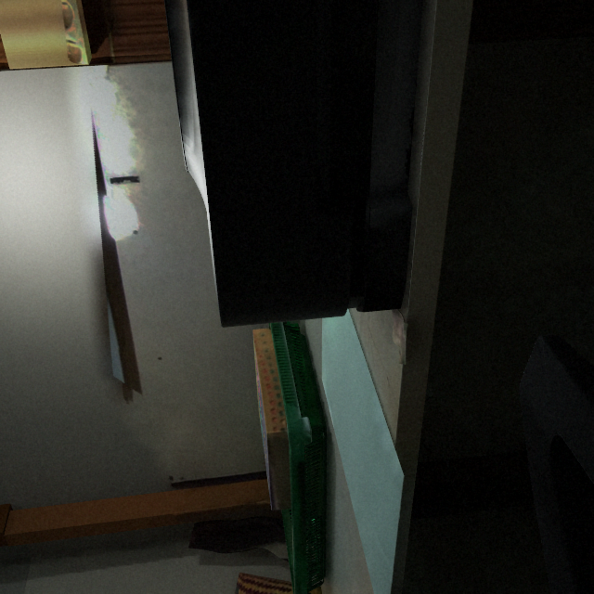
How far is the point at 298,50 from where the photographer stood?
1.020 feet

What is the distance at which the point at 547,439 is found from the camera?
100 mm

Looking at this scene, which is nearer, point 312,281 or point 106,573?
point 312,281

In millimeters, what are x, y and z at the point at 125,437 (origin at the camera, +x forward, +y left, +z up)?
(1142, 288, -237)

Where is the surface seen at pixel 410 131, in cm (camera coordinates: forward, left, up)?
(35.7, -6.0, 8.7)

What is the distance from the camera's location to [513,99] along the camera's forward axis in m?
0.899

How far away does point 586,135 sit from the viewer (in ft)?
3.094

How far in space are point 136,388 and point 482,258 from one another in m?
0.579

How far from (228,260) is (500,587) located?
3.534 feet

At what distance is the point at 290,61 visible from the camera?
1.028ft

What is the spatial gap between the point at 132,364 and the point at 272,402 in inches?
11.55

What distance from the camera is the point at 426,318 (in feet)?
1.347

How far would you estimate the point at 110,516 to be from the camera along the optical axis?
1177 mm

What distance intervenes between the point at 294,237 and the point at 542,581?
110.4 cm

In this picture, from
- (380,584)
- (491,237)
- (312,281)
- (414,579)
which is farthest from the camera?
(414,579)

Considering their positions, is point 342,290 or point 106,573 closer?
point 342,290

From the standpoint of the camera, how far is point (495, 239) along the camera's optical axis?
1.019 metres
